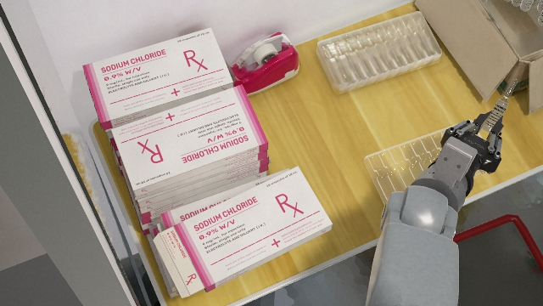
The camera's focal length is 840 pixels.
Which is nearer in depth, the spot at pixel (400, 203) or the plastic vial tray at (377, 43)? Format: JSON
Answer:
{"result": "spot at pixel (400, 203)"}
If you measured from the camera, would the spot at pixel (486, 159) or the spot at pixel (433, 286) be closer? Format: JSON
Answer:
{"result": "spot at pixel (433, 286)"}
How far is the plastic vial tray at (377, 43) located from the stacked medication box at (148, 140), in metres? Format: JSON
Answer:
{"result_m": 0.49}
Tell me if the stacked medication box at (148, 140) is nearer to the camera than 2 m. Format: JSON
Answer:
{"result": true}
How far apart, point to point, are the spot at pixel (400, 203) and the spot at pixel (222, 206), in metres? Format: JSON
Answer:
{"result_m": 0.28}
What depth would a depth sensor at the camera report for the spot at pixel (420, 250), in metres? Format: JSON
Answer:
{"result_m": 1.00}
